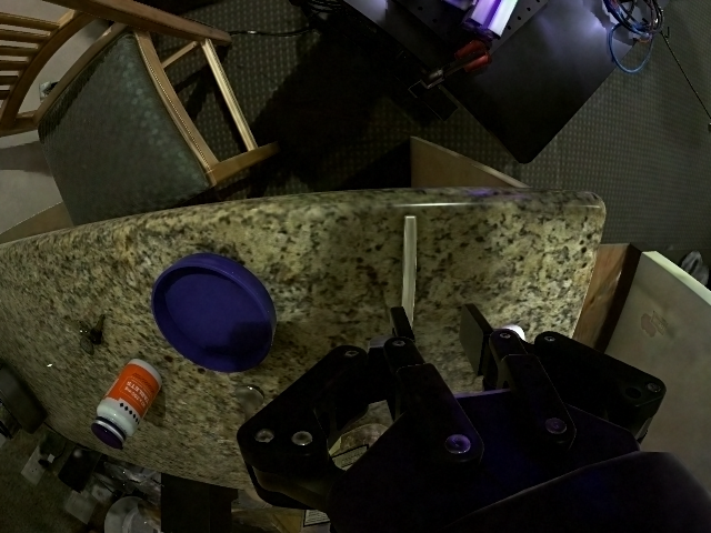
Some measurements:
The z-distance from the camera to the white spoon at column 410, row 289 is 255 mm.
Of the spot at column 61, row 356 and the wooden chair at column 119, row 89, the one farther from the camera is the wooden chair at column 119, row 89.
The spot at column 341, row 167 is at a depth of 1148 mm.
